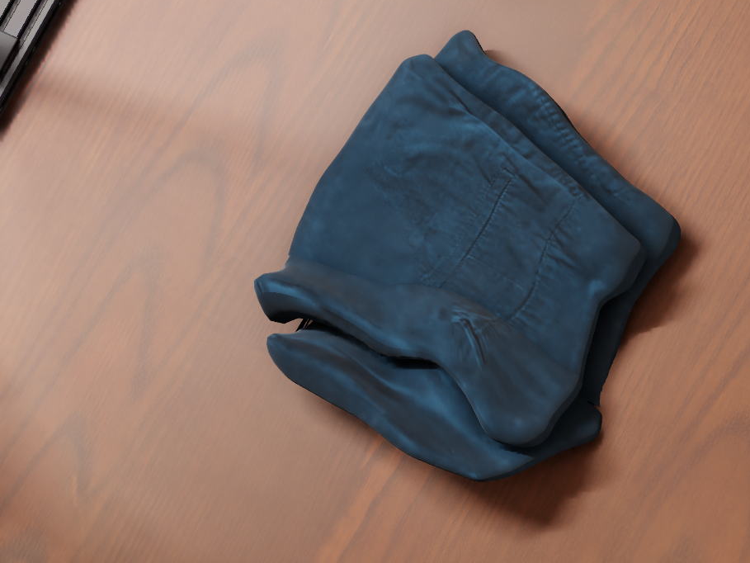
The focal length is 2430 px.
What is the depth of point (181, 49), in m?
1.915
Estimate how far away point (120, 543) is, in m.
1.824
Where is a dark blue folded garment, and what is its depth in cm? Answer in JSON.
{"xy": [469, 259], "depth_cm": 179.1}
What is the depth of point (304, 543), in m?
1.806
